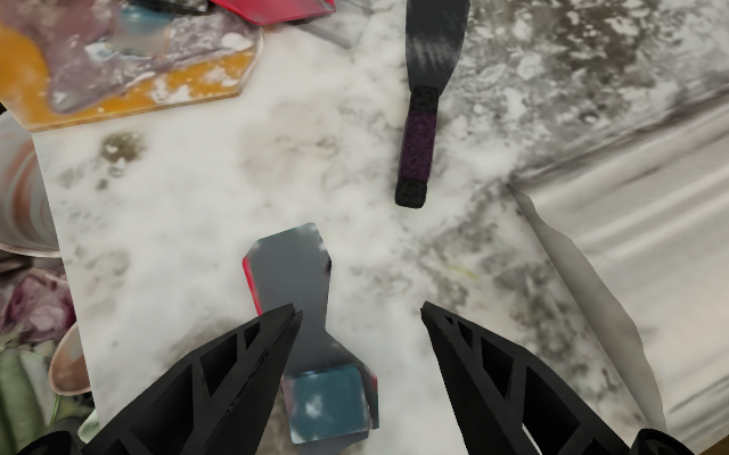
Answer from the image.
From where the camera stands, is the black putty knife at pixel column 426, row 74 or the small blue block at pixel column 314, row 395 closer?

small blue block

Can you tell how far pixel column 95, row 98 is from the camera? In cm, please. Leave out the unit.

17.3

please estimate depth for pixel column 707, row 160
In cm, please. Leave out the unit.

15.2

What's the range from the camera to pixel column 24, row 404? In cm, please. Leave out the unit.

64.7

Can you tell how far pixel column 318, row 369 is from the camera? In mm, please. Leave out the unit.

146

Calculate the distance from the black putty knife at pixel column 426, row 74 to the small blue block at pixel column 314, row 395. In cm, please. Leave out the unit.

20.3

